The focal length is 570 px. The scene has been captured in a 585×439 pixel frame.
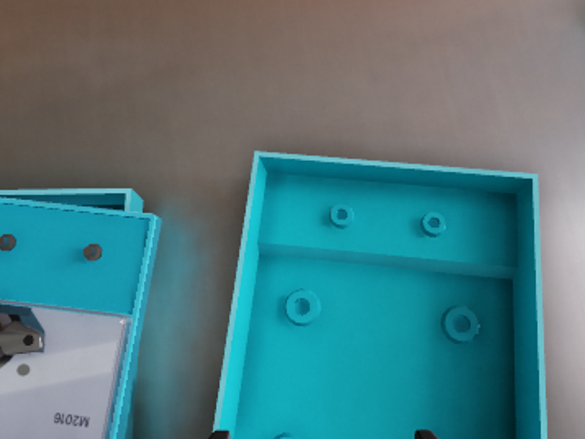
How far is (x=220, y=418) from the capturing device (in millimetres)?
178

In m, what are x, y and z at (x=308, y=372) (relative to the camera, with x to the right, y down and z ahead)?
(0.006, 0.050, 0.200)

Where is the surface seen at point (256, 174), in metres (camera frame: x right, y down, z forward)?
(-0.012, -0.016, 0.195)

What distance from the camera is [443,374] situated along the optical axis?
0.644 ft

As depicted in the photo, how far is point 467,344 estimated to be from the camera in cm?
19.8

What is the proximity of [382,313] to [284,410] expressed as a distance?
45 mm

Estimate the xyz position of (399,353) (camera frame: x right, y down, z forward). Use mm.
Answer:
(36, 44, 199)

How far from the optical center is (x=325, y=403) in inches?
7.79

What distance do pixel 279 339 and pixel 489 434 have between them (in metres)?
0.07

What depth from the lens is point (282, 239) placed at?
0.20 m

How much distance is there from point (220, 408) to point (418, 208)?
0.09 meters

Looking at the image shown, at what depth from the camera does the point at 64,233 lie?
191 mm

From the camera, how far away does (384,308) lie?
20.3 centimetres

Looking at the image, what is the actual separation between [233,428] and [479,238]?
0.10m

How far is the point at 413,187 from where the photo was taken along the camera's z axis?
0.20m

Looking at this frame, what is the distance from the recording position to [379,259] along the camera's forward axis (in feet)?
0.67

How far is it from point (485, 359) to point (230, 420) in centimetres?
8.6

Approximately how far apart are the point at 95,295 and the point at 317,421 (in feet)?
0.27
